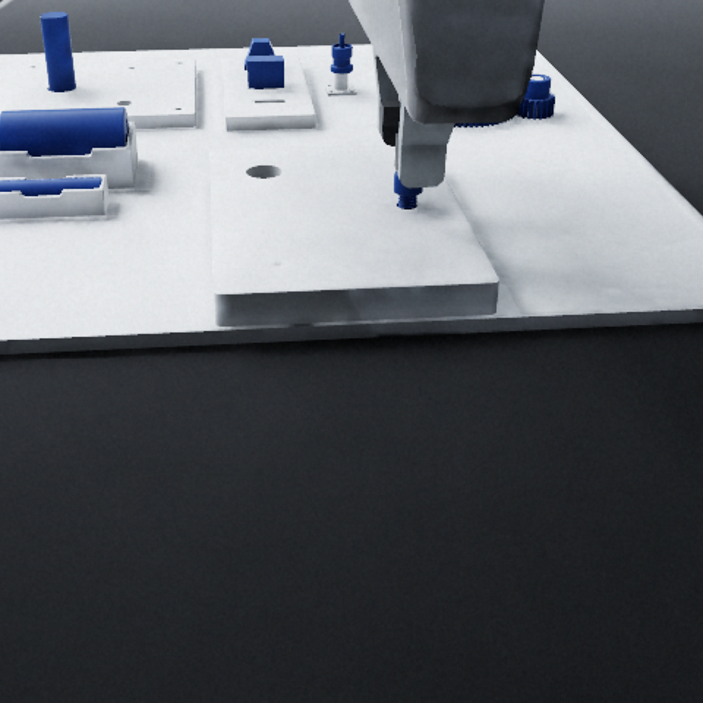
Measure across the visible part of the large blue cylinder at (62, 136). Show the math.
True size ≈ 2.3 cm
Opposite edges: (62, 108), (63, 155)
Apparent size = √((63 − 62)² + (155 − 108)²) = 47 px
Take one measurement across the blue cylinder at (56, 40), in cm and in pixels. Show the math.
True size ≈ 4.4 cm
Opposite edges: (53, 11), (63, 91)
Apparent size = √((63 − 53)² + (91 − 11)²) = 81 px
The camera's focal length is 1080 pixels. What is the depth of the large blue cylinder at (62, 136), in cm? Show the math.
Depth = focal length × true size / apparent size = 1080 × 2.3 / 47 = 52.9 cm
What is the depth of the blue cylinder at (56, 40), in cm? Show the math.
Depth = focal length × true size / apparent size = 1080 × 4.4 / 81 = 58.7 cm
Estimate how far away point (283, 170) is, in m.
0.498
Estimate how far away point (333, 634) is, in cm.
27.6
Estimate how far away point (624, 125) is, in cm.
61.0
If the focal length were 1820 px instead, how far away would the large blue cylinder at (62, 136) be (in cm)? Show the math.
Depth = focal length × true size / apparent size = 1820 × 2.3 / 47 = 89.1 cm
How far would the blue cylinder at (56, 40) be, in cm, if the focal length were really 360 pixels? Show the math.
Depth = focal length × true size / apparent size = 360 × 4.4 / 81 = 19.6 cm
